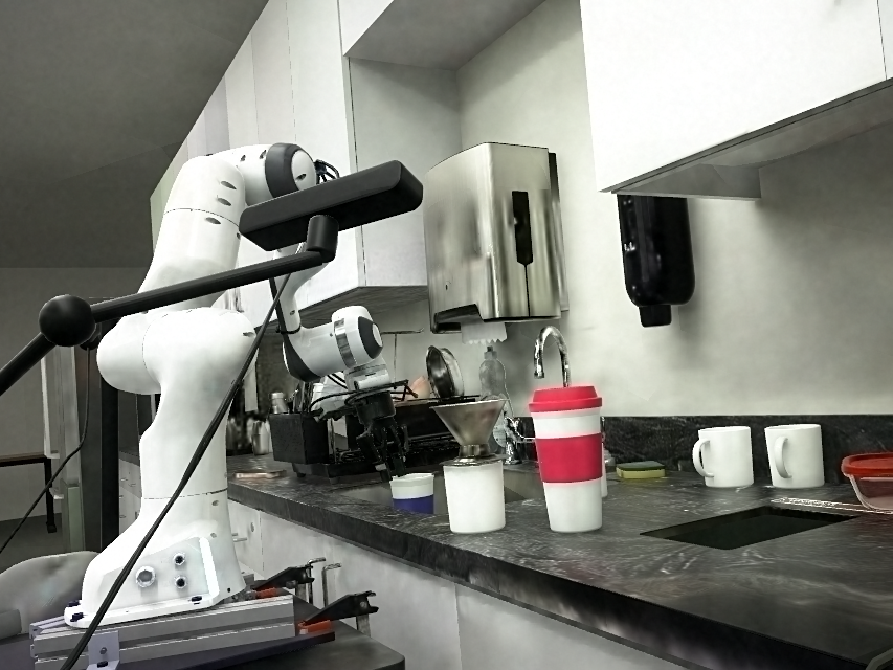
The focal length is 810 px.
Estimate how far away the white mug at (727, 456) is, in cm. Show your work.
Real size ≈ 9.5 cm
Opposite edges: (693, 459), (751, 455)
Size in the image = √((751 - 693)² + (459 - 455)²) = 58 px
Depth = focal length × real size / size in the image = 810 × 9.5 / 58 = 132.7 cm
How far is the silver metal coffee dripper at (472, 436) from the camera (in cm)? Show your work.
Real size ≈ 8.1 cm
Opposite edges: (469, 402), (476, 464)
Size in the image = √((476 - 469)² + (464 - 402)²) = 62 px
Depth = focal length × real size / size in the image = 810 × 8.1 / 62 = 105.8 cm
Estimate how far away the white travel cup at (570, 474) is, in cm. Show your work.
Real size ≈ 15.2 cm
Opposite edges: (565, 410), (575, 532)
Size in the image = √((575 - 565)² + (532 - 410)²) = 122 px
Depth = focal length × real size / size in the image = 810 × 15.2 / 122 = 100.9 cm
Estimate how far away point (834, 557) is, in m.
0.783
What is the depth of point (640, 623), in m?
0.696
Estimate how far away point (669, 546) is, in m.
0.889
